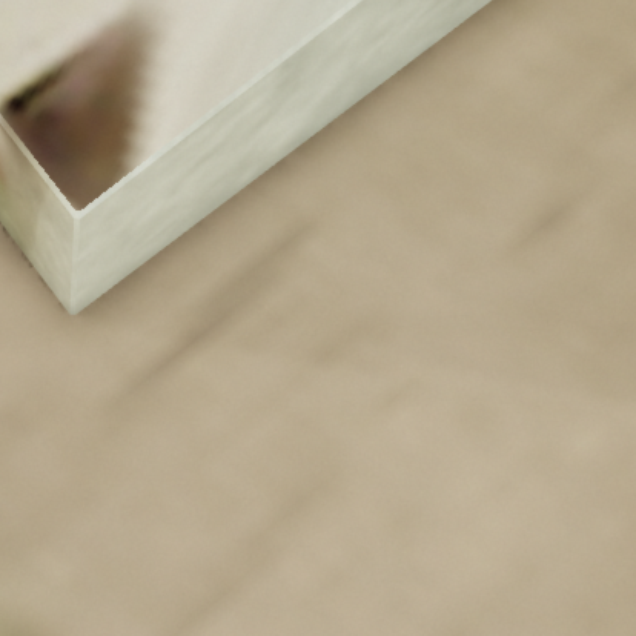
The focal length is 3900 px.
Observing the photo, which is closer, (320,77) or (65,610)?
(65,610)

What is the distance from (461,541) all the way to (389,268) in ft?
0.174

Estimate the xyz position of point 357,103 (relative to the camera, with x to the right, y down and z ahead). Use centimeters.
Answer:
(0.6, -3.4, 62.6)

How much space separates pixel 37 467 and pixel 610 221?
0.103 metres

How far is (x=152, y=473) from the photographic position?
1.888 ft

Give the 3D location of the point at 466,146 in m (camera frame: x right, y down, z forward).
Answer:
(0.024, -0.027, 0.622)

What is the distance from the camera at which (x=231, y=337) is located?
593mm

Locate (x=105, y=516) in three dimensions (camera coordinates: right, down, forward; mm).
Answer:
(-31, 29, 570)

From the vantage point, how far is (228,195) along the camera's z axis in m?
0.609

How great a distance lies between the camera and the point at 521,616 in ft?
1.849

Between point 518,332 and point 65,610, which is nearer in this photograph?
point 65,610

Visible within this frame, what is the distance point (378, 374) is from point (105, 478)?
4.6 centimetres

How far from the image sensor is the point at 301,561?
567mm

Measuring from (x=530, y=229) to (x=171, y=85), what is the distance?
0.207ft

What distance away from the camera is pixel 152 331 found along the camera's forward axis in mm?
593

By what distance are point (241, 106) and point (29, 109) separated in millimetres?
33

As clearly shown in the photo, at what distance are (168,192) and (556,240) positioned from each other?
63 millimetres

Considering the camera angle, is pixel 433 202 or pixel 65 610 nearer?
pixel 65 610

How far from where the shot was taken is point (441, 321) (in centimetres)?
59.8

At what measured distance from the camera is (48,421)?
58.0cm

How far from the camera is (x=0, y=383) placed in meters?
0.584
